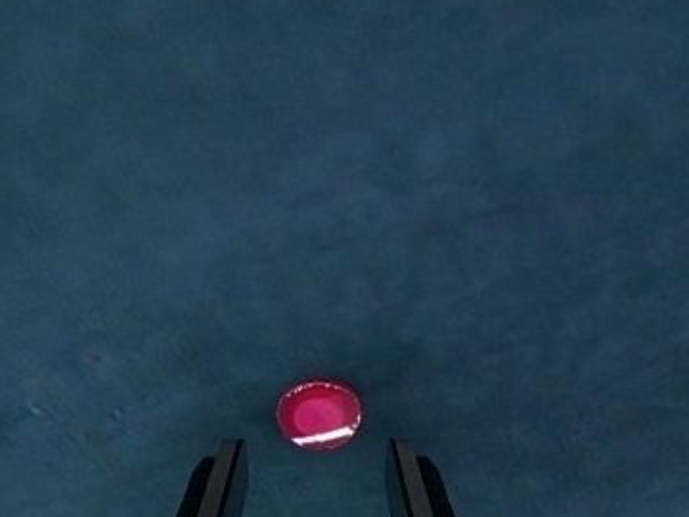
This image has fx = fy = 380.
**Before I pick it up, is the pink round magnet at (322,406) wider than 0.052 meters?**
No

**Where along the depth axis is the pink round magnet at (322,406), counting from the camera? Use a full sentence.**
The pink round magnet at (322,406) appears at a camera distance of 5 inches.

